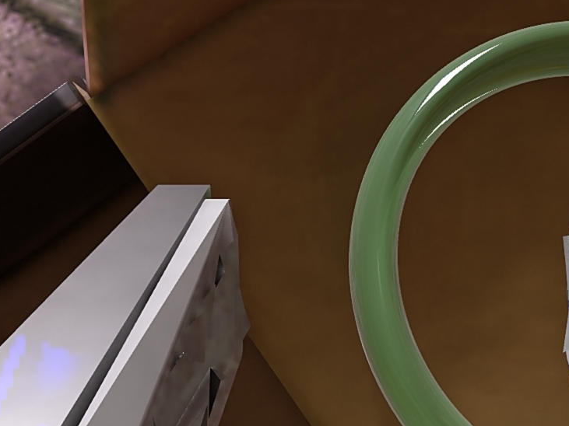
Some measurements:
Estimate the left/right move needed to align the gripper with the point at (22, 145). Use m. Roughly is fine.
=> 0.06 metres to the left
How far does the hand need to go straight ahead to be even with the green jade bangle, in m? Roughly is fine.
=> 0.05 metres
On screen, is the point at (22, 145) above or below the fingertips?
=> above
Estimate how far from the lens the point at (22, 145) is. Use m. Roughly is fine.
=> 0.13 metres
